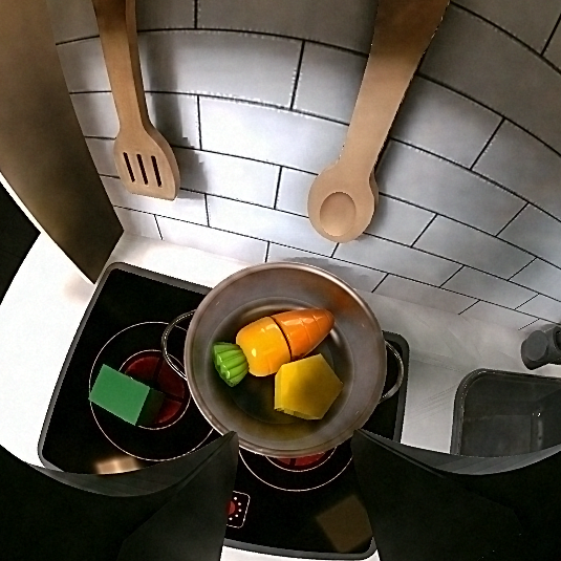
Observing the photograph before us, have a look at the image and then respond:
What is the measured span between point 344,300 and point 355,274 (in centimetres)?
4.6

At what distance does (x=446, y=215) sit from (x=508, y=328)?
0.667 ft

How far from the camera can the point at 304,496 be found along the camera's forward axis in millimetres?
167

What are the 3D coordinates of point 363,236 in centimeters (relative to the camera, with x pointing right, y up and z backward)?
(5.7, 3.0, -19.3)

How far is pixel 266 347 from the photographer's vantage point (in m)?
0.177

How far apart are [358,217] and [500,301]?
0.619 feet

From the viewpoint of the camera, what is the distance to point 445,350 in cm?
23.5

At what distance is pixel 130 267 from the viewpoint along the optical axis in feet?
0.769

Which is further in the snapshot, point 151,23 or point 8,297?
point 8,297

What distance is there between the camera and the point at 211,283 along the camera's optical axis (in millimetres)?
241

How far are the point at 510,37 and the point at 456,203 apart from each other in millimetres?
101

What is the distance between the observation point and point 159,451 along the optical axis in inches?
6.71

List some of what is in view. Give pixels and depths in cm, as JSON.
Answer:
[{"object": "green block", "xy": [145, 406], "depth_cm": 15.5}, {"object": "wooden spoon", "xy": [349, 211], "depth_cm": 14.7}, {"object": "toy carrot", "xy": [303, 326], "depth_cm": 19.0}, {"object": "yellow block", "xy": [314, 378], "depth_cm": 16.8}]

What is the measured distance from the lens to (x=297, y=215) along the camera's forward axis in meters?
0.191

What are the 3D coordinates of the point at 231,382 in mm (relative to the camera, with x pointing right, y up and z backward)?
(-31, -64, -175)

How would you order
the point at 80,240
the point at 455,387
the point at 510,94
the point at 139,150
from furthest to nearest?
the point at 455,387
the point at 80,240
the point at 139,150
the point at 510,94

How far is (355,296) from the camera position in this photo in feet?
0.614

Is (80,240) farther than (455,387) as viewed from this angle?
No
